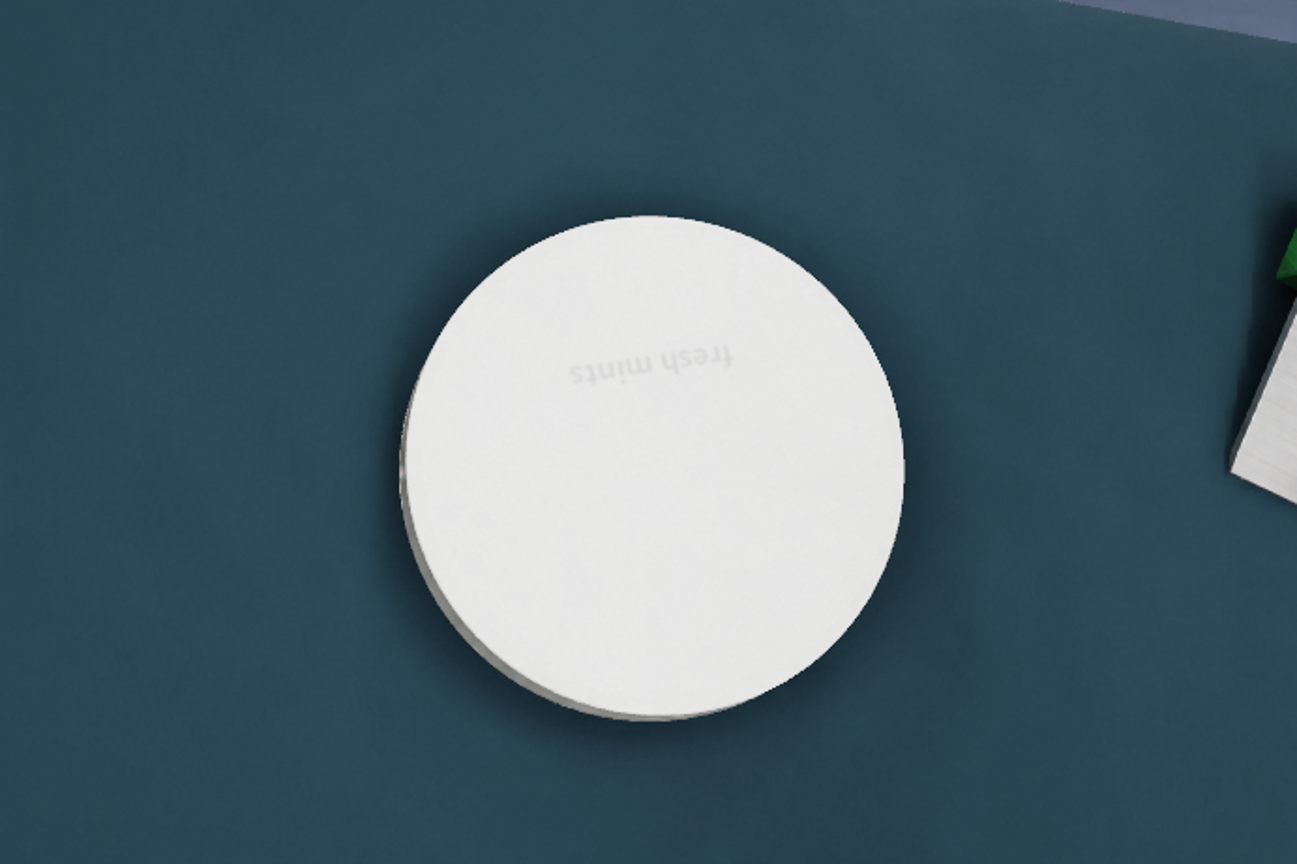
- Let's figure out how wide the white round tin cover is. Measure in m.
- about 0.073 meters
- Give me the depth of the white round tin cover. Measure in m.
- about 0.145 meters
